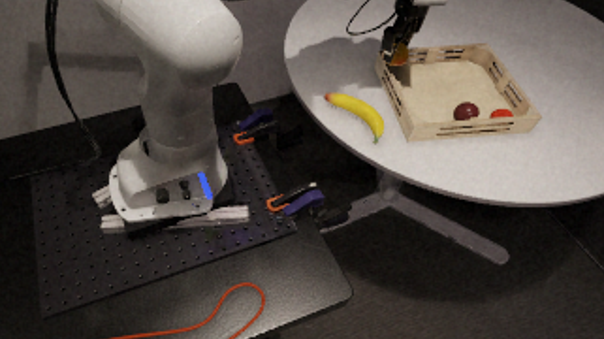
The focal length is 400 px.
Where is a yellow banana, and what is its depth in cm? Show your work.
Location: (375, 123)
Edge pixels: (336, 92), (382, 133)
Size in pixels = sqrt((382 - 336)^2 + (133 - 92)^2) = 62 px
True size ≈ 15.4 cm
Distance from the camera = focal length * true size / size in pixels = 400 * 15.4 / 62 = 99.4 cm
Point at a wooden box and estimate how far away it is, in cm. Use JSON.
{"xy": [450, 81], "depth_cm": 106.0}
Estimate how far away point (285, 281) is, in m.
0.697
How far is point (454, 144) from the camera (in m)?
0.941
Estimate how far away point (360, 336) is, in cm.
140.4
